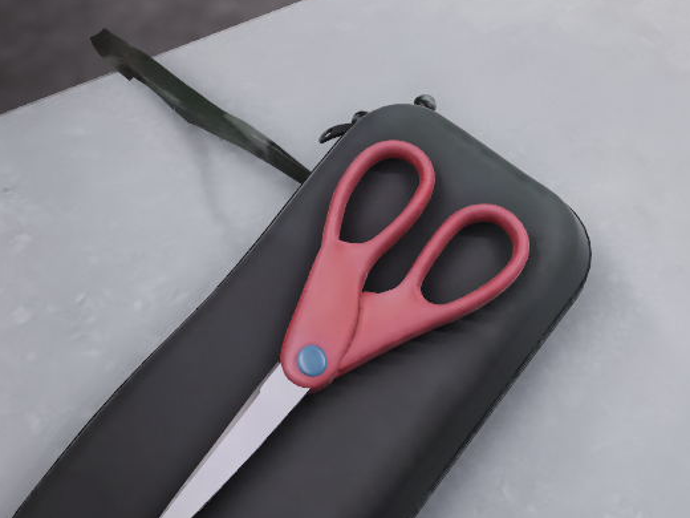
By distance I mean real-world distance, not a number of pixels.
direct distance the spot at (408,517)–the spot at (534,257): 10 centimeters
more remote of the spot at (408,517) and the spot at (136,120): the spot at (136,120)
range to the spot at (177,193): 51 centimeters
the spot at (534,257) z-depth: 43 centimeters
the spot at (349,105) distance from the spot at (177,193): 8 centimeters
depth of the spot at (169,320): 48 centimeters
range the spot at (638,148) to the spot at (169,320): 20 centimeters
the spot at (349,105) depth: 52 centimeters
